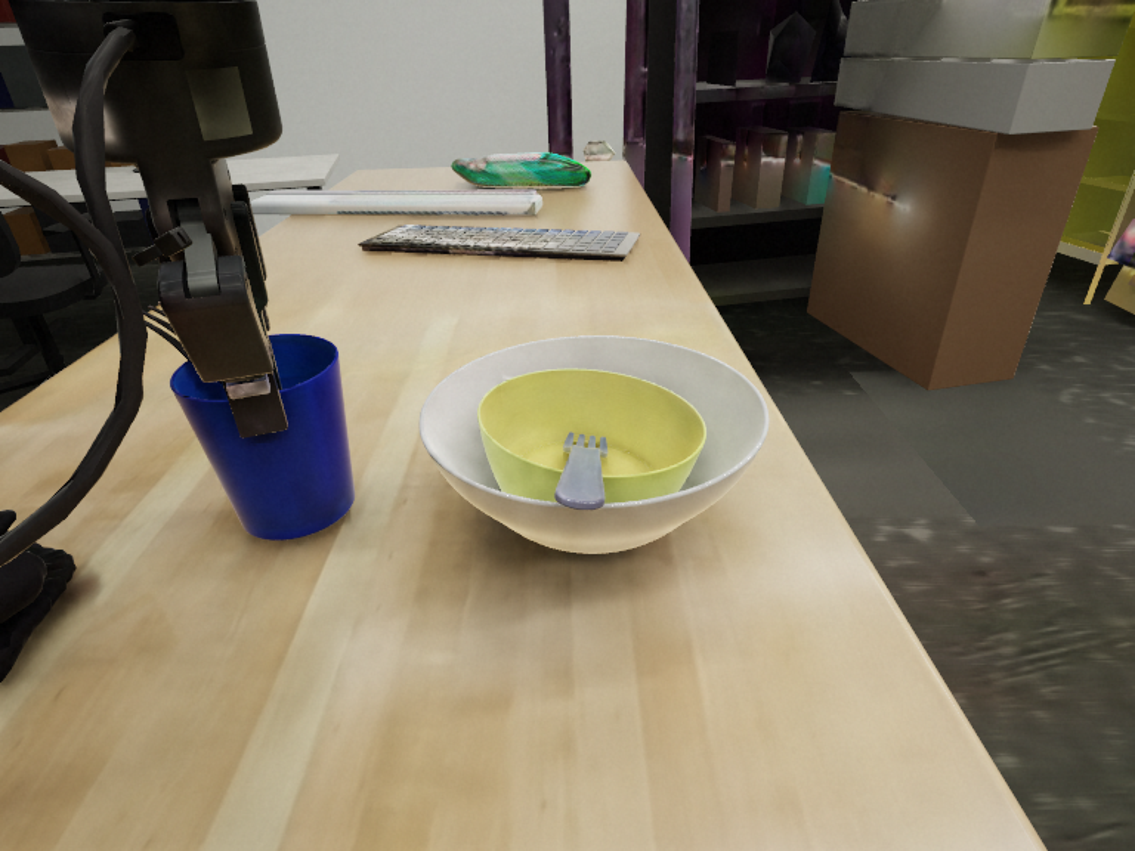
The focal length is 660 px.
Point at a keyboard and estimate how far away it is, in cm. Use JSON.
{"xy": [516, 245], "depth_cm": 84.4}
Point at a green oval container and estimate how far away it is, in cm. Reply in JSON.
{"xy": [526, 169], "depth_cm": 117.4}
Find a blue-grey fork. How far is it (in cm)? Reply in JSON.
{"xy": [587, 472], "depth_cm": 27.1}
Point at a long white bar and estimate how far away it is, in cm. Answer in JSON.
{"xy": [401, 198], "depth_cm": 106.2}
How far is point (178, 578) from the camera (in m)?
0.347
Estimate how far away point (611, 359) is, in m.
0.412
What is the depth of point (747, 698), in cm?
27.3
